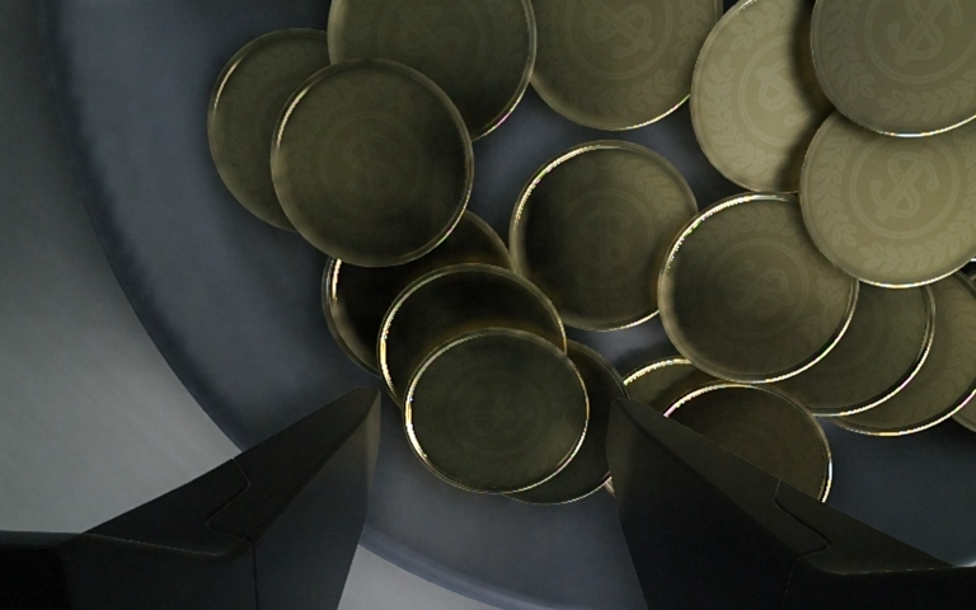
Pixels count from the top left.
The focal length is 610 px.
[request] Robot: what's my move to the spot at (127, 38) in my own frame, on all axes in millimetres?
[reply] Left by 57 millimeters, up by 63 millimeters and forward by 8 millimeters
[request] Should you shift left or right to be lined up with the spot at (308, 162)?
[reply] Left
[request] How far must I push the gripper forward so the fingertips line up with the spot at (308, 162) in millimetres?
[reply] 8 millimeters
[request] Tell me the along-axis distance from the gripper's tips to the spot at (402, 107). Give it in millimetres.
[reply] 8 millimeters
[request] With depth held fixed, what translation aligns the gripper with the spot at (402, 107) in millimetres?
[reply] Left by 15 millimeters and up by 53 millimeters
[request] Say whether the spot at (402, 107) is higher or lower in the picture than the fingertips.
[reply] Higher
